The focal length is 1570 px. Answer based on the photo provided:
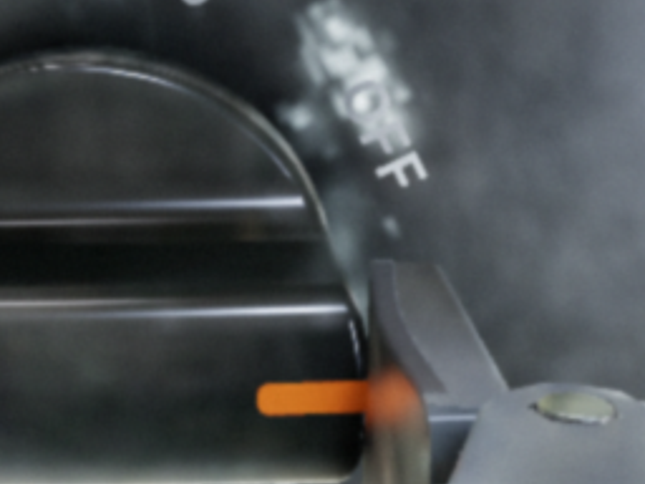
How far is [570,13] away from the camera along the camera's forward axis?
15.9 centimetres

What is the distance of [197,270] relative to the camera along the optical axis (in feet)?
0.44

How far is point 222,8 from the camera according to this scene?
0.511ft

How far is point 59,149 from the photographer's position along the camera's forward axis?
142mm

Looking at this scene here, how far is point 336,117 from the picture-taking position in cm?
16.0

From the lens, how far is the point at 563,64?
0.526 feet

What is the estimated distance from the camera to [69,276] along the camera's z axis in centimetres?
13.1

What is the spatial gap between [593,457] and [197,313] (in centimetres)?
4.4

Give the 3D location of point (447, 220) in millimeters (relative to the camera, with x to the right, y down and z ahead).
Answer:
(13, -2, 164)

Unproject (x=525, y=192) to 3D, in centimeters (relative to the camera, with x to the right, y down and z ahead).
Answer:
(2.1, -0.5, 16.4)

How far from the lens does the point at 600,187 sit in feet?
0.54

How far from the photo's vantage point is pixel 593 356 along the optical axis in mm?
169

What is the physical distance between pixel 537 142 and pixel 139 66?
0.144 feet

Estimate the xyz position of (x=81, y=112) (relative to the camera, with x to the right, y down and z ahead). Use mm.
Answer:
(-22, -12, 141)
